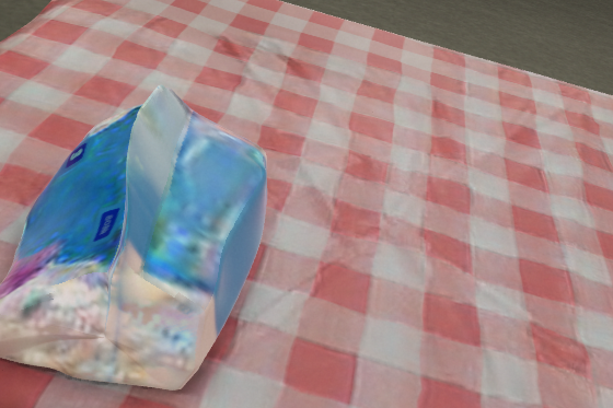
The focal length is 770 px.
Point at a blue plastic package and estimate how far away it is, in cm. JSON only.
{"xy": [135, 190], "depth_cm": 30.5}
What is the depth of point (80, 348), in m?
0.31
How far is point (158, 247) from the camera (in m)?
0.31
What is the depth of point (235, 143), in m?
0.39
